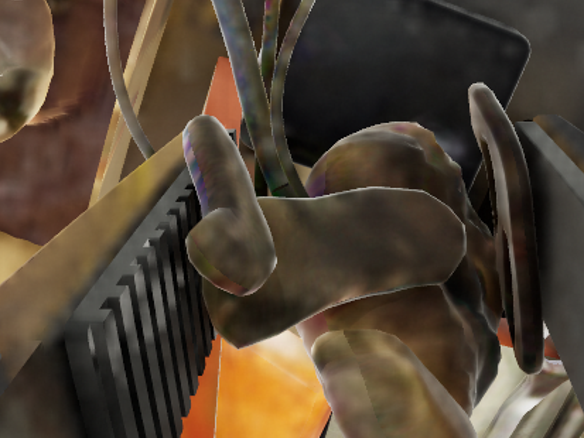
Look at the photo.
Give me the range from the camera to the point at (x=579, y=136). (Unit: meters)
Approx. 0.093 metres
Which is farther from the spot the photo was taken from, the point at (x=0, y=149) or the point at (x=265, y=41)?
The point at (x=0, y=149)
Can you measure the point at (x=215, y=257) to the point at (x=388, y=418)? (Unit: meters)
Approx. 0.025 metres
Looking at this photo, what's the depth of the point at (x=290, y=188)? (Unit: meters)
Approx. 0.099 metres
